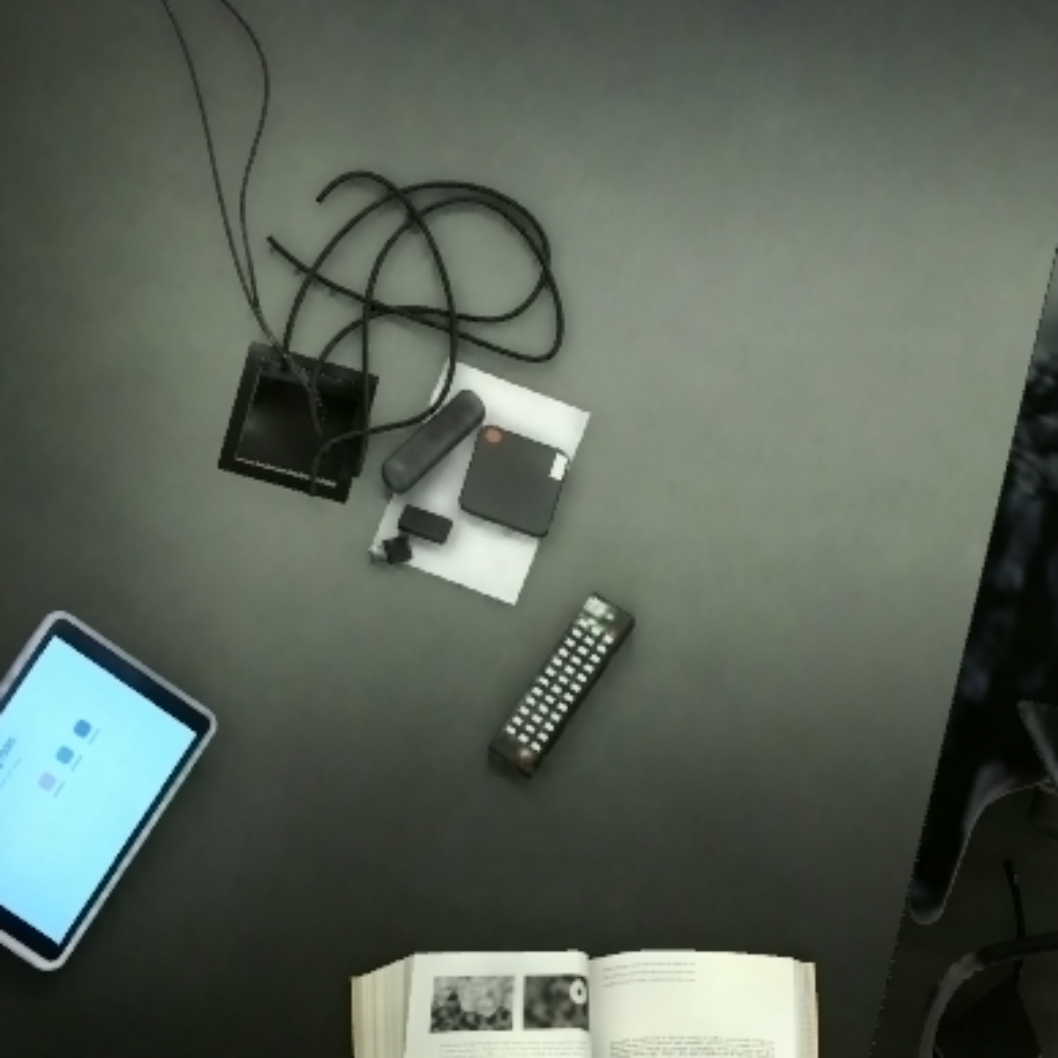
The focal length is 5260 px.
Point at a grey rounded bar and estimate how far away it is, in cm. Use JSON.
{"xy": [454, 426], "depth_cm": 462.1}
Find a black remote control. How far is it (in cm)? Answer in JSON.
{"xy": [601, 631], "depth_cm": 456.1}
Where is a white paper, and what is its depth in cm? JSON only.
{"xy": [467, 552], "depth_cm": 459.8}
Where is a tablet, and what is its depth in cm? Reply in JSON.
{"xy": [12, 868], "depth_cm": 441.5}
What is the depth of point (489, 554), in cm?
459.9
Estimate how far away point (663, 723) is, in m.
4.562
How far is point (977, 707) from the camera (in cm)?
488.6
